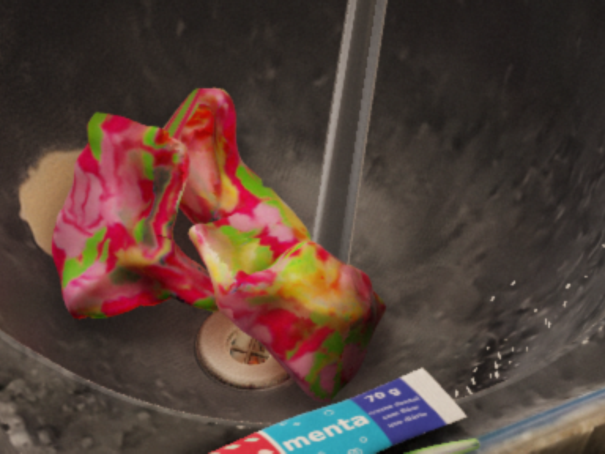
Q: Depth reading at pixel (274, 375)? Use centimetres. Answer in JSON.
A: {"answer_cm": 171}
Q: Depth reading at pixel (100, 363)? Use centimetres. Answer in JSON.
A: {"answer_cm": 168}
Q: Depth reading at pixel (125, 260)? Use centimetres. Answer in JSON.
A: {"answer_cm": 168}
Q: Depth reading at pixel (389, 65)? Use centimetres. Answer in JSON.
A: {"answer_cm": 177}
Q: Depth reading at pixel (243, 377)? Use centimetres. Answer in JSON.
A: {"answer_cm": 171}
